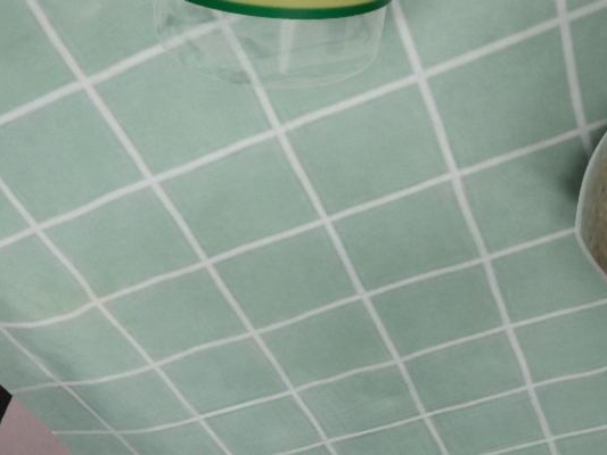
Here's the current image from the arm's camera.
> how far away is point x=433, y=243 from the camera in this shot
A) 240 mm B) 167 mm
A)
> Give the depth of point x=326, y=324 relative to the camera.
A) 264 mm B) 464 mm C) 151 mm D) 86 mm
A)
> How far is point x=498, y=352 from where the picture was taken?
A) 124 mm B) 274 mm C) 184 mm
B)
